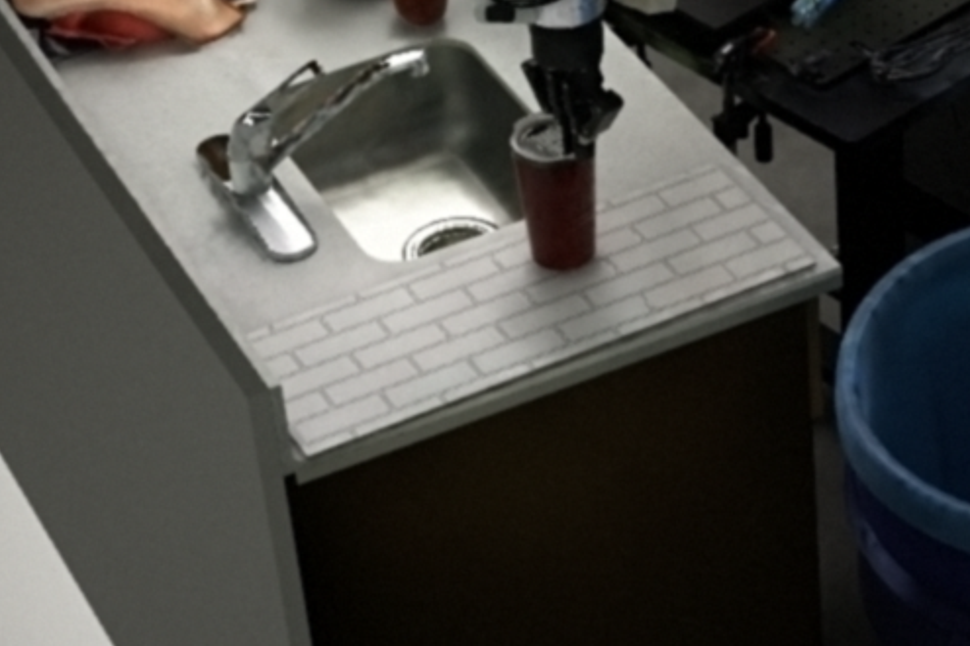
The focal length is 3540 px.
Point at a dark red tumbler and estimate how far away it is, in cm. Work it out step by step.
Position in the image: (545, 204)
Opposite edges: (523, 212), (595, 204)
Apparent size = sqrt((595 - 523)^2 + (212 - 204)^2) = 72 px
Real size ≈ 7.5 cm
Depth = focal length * real size / apparent size = 3540 * 7.5 / 72 = 368.8 cm
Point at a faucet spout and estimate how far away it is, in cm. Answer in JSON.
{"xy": [259, 175], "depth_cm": 382.6}
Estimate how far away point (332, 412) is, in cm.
355.2
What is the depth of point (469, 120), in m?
4.165
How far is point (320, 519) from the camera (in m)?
3.571
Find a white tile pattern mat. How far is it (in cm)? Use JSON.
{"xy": [373, 365], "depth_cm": 360.7}
